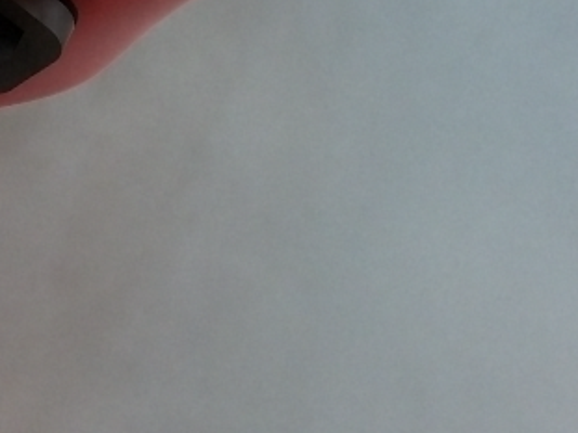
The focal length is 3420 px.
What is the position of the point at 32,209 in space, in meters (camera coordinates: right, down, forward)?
(-0.045, -0.001, 0.607)

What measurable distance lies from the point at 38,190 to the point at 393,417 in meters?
0.077

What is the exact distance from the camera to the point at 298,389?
0.615 m

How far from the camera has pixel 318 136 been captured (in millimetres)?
642

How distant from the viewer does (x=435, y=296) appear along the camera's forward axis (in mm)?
637

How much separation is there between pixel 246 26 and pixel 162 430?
0.289 ft

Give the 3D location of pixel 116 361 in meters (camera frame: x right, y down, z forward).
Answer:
(-0.030, 0.025, 0.601)

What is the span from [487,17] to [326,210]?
0.206 feet

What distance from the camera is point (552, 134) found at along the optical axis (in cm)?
66.7

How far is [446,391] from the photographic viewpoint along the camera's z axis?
629mm

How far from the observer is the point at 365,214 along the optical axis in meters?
0.639

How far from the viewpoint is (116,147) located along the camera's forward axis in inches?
24.43

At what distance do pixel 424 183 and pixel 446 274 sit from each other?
0.062 feet

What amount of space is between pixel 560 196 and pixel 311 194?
5.5cm

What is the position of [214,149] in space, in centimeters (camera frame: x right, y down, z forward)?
(-1.4, -1.2, 63.0)

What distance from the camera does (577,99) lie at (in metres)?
0.674

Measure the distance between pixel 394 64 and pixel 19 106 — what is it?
81 mm

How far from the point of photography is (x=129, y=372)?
1.971ft
